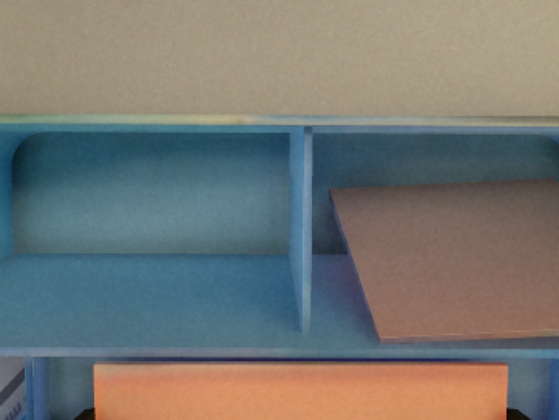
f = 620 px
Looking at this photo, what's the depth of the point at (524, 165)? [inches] 8.3in
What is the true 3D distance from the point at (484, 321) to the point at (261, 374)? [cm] 4.6cm
